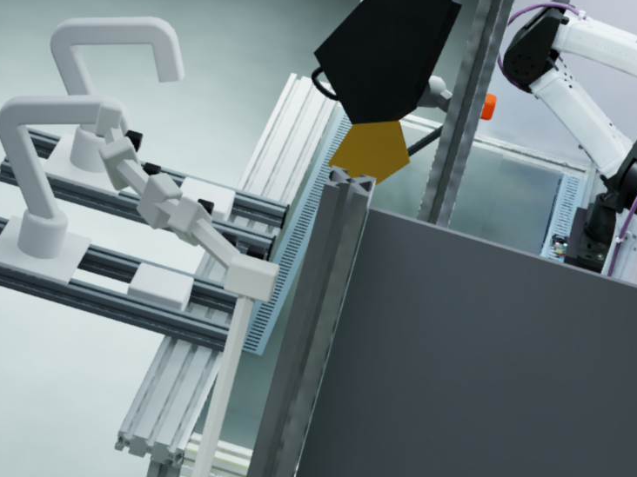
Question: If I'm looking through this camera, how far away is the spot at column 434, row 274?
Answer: 8.5 feet

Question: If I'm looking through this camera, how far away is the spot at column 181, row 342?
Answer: 13.8 feet

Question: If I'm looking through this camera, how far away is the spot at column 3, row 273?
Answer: 13.8 feet

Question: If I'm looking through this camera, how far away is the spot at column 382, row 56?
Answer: 12.2 feet

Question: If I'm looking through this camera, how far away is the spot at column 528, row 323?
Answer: 8.5 feet

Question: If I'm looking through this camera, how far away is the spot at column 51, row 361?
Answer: 18.3 feet

